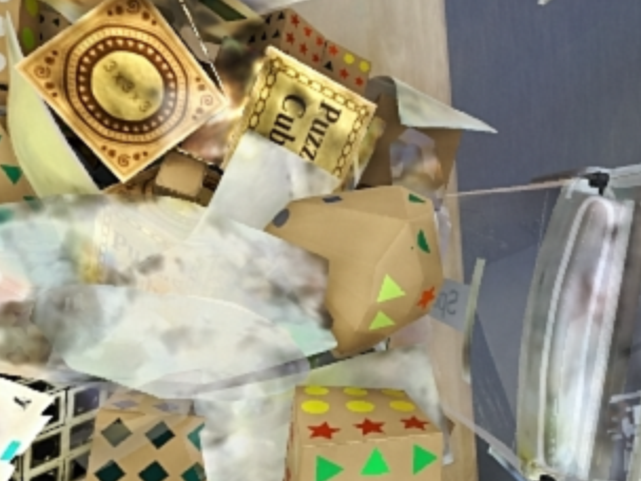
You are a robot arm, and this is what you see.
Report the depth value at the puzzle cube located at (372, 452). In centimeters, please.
approx. 16.5 centimeters
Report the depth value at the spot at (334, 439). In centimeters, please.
approx. 16.5 centimeters
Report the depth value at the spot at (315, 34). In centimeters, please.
approx. 25.1 centimeters
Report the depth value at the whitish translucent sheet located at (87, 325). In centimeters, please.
approx. 20.3 centimeters
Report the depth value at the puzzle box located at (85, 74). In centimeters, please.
approx. 19.4 centimeters
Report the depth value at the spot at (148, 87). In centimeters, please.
approx. 19.9 centimeters
